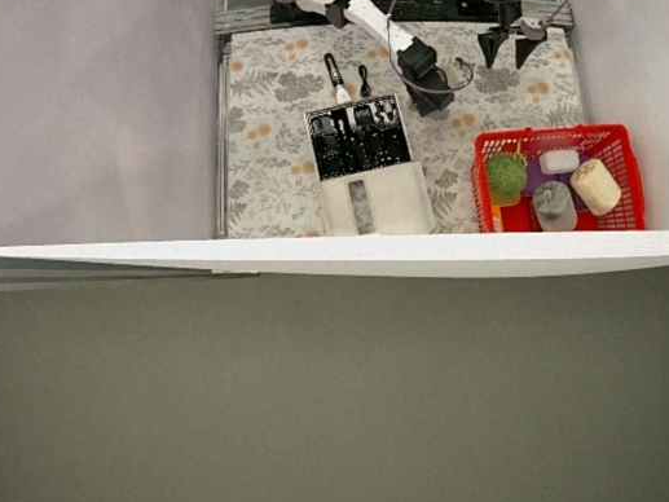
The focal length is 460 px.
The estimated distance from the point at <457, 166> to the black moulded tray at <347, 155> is 32 cm.
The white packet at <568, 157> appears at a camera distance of 113 cm.
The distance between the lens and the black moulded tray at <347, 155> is 129 cm.
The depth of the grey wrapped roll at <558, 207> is 108 cm.
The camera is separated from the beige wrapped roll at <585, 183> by 104 cm.
